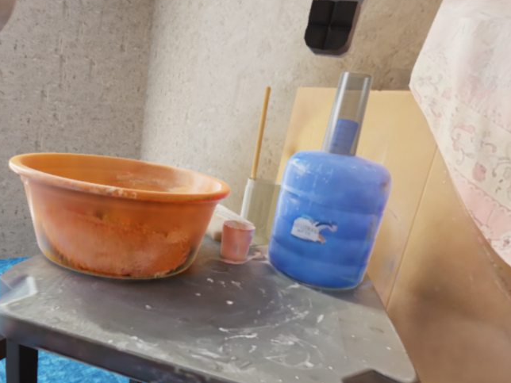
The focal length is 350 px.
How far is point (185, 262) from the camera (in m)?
0.73
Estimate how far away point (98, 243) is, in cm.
62.9
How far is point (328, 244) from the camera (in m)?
0.76
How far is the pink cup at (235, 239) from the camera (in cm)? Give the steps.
Actual size ≈ 7.1 cm
Edges: (222, 238), (250, 242)
Size in pixels = √((250 - 222)² + (242 - 238)²) = 28 px
Distance = focal length × actual size / size in pixels = 350 × 7.1 / 28 = 88.8 cm
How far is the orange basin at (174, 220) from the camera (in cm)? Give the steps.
Actual size ≈ 33.9 cm
Edges: (29, 207), (206, 229)
Size in pixels = √((206 - 29)² + (229 - 207)²) = 178 px
Distance = focal length × actual size / size in pixels = 350 × 33.9 / 178 = 66.7 cm
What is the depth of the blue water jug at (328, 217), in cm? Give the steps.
Actual size ≈ 28.9 cm
Edges: (311, 285), (344, 155)
Size in pixels = √((344 - 311)² + (285 - 155)²) = 134 px
Distance = focal length × actual size / size in pixels = 350 × 28.9 / 134 = 75.5 cm
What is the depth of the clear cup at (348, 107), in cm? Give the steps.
Actual size ≈ 16.7 cm
Edges: (338, 154), (356, 72)
Size in pixels = √((356 - 338)² + (154 - 72)²) = 84 px
Distance = focal length × actual size / size in pixels = 350 × 16.7 / 84 = 69.6 cm
